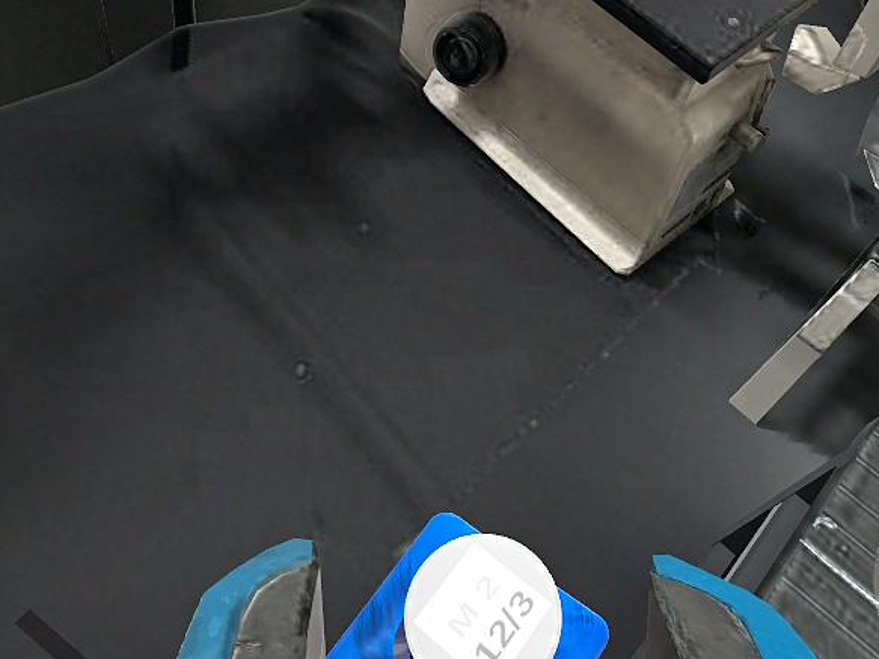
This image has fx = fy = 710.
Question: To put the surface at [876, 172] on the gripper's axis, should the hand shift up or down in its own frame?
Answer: up

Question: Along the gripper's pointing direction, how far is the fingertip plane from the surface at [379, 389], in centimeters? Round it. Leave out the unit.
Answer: 27

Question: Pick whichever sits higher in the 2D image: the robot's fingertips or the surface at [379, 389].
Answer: The surface at [379, 389]

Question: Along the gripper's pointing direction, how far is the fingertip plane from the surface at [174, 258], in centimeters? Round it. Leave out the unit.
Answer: 32

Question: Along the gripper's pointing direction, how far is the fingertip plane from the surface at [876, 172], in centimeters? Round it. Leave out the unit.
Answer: 24

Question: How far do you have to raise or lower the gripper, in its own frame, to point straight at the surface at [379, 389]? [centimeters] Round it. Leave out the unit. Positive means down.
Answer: +5

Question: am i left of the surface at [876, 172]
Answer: Yes

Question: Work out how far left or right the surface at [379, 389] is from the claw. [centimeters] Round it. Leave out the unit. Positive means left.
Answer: +6

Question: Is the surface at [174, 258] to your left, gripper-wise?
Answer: Yes

